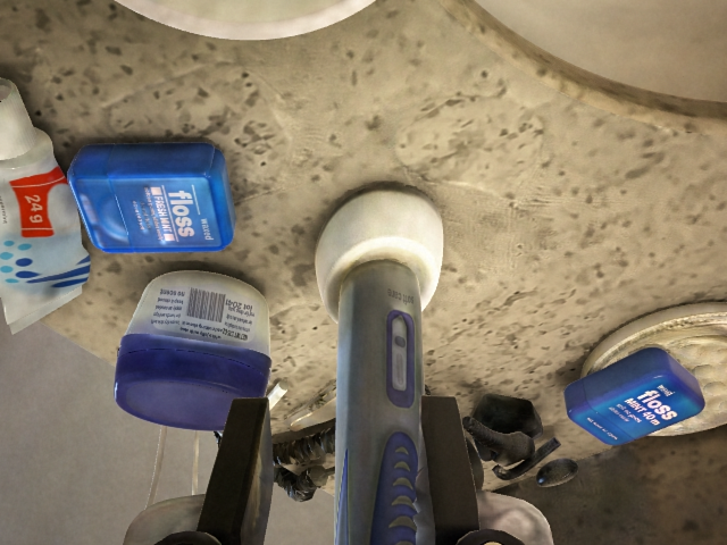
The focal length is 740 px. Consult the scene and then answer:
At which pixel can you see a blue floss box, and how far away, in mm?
(128, 212), 257 mm

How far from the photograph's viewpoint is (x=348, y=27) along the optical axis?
22.6 centimetres

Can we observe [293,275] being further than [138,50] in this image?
Yes

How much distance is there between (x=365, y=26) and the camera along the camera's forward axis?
0.23 meters

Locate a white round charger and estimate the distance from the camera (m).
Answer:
(400, 210), 0.259 m

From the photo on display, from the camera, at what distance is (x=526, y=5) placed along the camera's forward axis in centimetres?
27.7

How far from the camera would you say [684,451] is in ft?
1.22

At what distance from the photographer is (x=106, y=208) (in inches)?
10.07

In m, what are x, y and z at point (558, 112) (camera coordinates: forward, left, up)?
(0.248, -0.065, 0.053)

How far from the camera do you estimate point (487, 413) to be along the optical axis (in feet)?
1.17

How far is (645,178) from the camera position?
0.879 ft

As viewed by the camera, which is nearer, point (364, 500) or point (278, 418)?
point (364, 500)

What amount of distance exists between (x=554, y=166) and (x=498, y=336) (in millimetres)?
95

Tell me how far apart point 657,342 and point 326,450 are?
16.5 cm

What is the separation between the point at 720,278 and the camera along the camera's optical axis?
1.001 feet

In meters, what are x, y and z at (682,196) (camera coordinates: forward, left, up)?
(0.274, -0.117, 0.028)

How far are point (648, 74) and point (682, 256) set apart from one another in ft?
0.24

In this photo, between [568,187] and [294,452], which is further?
[294,452]

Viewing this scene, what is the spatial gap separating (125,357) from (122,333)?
67 mm
